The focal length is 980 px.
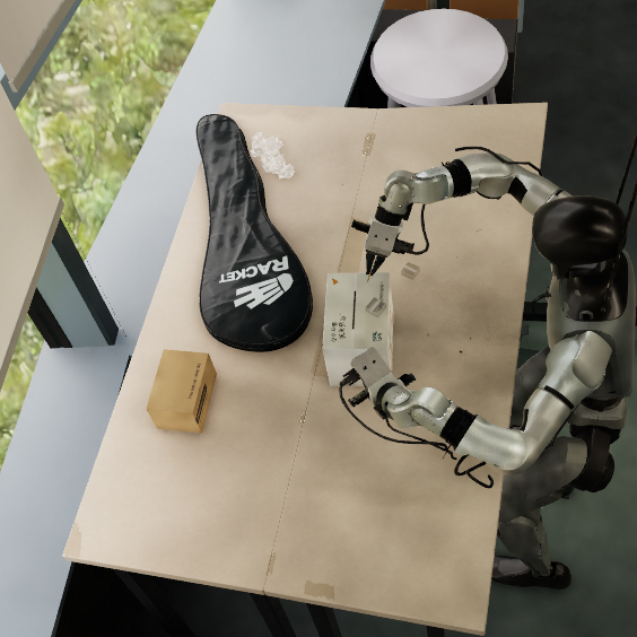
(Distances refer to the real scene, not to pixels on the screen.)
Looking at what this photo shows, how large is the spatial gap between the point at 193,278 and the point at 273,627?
76.1 centimetres

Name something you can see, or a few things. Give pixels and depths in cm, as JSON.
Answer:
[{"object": "clear crumpled plastic wrap", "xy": [259, 142], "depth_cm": 228.5}, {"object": "black racket bag", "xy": [247, 285], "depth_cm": 205.1}, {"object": "brown cardboard box", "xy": [175, 411], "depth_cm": 185.2}]

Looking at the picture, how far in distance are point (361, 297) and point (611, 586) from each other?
111.2 centimetres

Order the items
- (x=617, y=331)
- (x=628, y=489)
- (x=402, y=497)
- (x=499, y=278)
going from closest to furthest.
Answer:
(x=617, y=331) → (x=402, y=497) → (x=499, y=278) → (x=628, y=489)

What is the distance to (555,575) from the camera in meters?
2.426

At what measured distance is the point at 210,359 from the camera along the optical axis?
193.1 centimetres

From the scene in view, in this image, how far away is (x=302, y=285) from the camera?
204.4 cm

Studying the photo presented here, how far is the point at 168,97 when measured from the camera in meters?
2.876

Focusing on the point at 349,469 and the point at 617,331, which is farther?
the point at 349,469

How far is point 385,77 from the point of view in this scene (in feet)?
9.285

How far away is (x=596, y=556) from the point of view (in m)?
2.506

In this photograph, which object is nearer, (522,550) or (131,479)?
(131,479)

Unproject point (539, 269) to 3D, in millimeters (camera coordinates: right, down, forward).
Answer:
(667, -149, 2993)

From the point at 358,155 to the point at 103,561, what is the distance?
106.2 cm

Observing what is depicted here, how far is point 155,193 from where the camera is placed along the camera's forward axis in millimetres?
2675

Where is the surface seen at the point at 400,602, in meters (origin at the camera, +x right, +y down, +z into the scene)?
(0.139, 0.484, 1.699)

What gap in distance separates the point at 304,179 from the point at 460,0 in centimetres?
129.3

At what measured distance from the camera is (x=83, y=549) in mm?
1814
